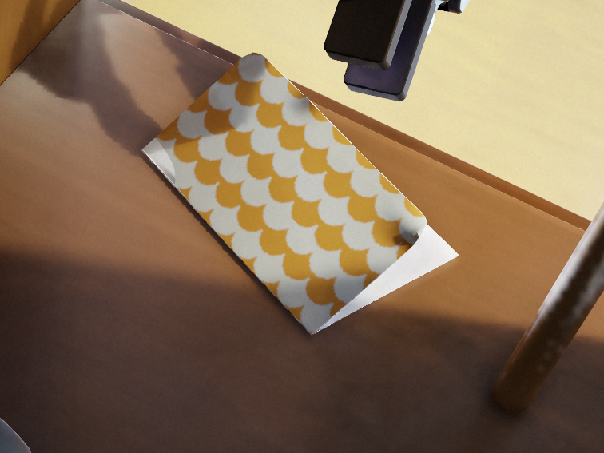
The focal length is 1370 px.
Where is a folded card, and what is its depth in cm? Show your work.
Position in the image: (280, 210)
Edges: (200, 96), (385, 294)
Span in pixels = sqrt((385 - 200)^2 + (294 - 96)^2) = 271 px
Physical span ≈ 9.3 cm
Distance = focal length * physical span / span in pixels = 1370 * 9.3 / 271 = 47.0 cm
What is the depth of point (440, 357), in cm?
44.6
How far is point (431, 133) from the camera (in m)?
2.210
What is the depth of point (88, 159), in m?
0.465
